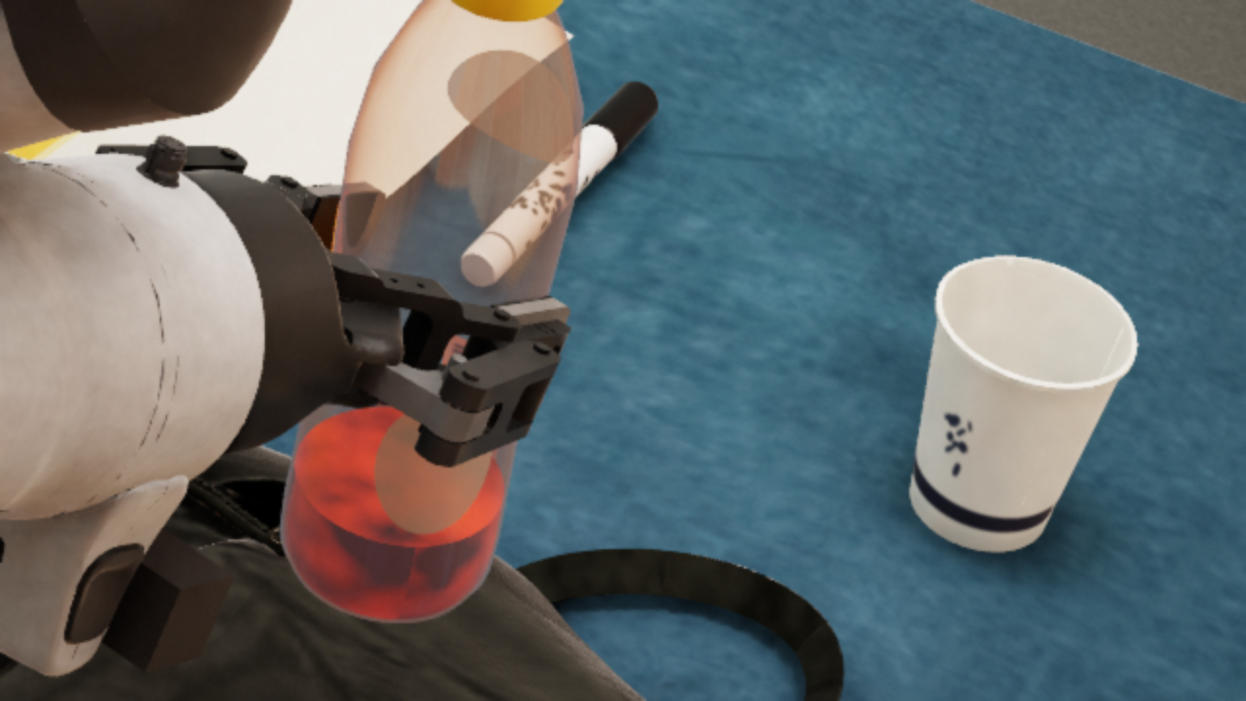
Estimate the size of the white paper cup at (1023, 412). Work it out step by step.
True size ≈ 10.7 cm
Opposite edges: (1005, 550), (1044, 260)
Size in the image = √((1044 − 1005)² + (550 − 260)²) = 293 px
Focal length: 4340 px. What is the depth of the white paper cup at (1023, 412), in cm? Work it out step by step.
Depth = focal length × true size / size in the image = 4340 × 10.7 / 293 = 158.5 cm
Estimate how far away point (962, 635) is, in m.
1.56
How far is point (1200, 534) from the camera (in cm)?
162.5
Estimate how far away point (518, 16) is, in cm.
117.1
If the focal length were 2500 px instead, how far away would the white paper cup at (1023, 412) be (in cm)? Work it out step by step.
Depth = focal length × true size / size in the image = 2500 × 10.7 / 293 = 91.3 cm
